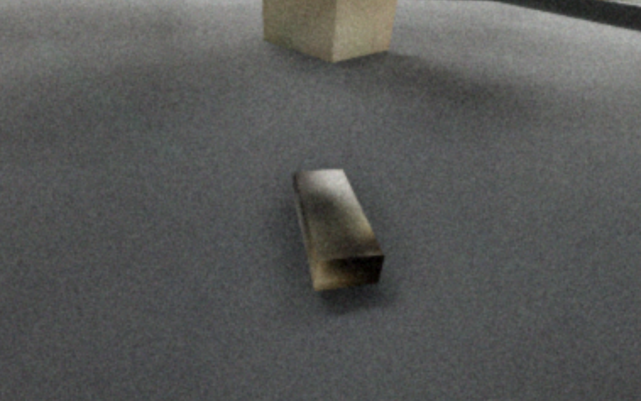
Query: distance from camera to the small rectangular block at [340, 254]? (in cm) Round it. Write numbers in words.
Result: seven centimetres
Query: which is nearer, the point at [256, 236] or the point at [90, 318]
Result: the point at [90, 318]
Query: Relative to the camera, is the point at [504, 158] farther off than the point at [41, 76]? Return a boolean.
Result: false
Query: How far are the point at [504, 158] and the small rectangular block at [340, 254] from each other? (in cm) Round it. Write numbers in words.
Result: nine centimetres
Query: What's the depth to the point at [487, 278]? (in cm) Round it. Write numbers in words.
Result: eight centimetres
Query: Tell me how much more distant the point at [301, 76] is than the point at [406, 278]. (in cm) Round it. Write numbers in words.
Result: eleven centimetres
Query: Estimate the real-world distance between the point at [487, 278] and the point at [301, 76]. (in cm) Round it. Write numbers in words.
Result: fourteen centimetres
